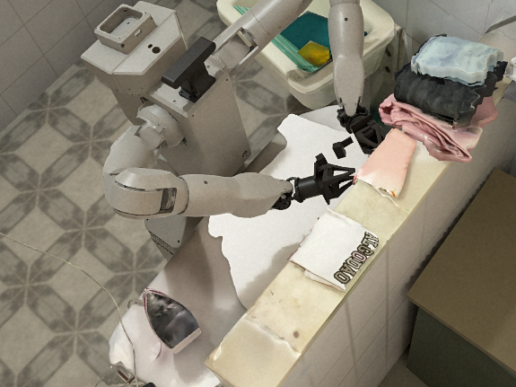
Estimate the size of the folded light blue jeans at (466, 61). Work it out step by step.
Actual span: about 18.2 cm
Edge pixels: (420, 51), (493, 68)
Span in pixels = sqrt((493 - 420)^2 + (68 - 51)^2) = 75 px
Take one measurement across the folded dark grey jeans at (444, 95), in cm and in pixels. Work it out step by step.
Actual span: about 23.9 cm
Edge pixels: (394, 95), (491, 95)
Span in pixels = 491 - 394 = 97 px
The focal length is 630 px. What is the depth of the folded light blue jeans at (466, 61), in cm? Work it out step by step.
Depth = focal length * actual span / span in pixels = 630 * 18.2 / 75 = 152.9 cm
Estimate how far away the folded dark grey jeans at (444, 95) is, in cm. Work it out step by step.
Depth = focal length * actual span / span in pixels = 630 * 23.9 / 97 = 155.2 cm
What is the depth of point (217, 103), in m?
1.835
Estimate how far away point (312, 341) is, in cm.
142.2
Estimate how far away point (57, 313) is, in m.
2.913
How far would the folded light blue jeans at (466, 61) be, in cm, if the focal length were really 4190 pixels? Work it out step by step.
Depth = focal length * actual span / span in pixels = 4190 * 18.2 / 75 = 1016.8 cm
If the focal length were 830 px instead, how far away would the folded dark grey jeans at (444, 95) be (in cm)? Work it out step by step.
Depth = focal length * actual span / span in pixels = 830 * 23.9 / 97 = 204.5 cm
